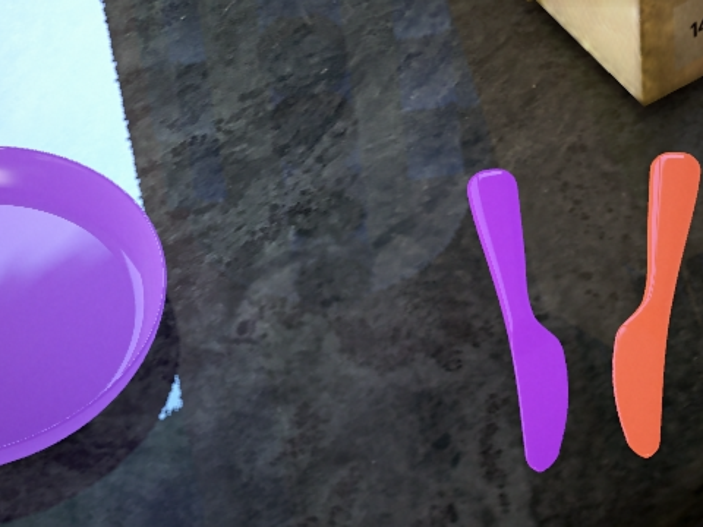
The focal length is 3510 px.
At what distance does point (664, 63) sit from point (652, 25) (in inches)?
1.11

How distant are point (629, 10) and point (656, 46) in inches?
0.94

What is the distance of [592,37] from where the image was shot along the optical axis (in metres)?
1.613

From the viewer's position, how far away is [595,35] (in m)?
1.609

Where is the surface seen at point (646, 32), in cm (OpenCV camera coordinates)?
(13.2, -10.3, 156.6)

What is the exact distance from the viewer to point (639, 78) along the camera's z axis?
158.8 cm

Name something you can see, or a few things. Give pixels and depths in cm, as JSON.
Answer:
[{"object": "orange knife", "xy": [639, 387], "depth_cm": 149.0}, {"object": "purple knife", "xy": [526, 331], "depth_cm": 151.4}]

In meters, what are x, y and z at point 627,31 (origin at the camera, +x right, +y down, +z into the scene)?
(0.124, -0.104, 1.575)

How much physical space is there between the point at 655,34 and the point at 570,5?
0.201ft

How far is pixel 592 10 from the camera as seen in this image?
5.245 feet

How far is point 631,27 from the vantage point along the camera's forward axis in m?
1.568

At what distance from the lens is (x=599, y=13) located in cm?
159.3

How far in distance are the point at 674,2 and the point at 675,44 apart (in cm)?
2.7

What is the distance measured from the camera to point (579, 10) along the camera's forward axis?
1.612 meters

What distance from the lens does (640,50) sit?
1.572 m
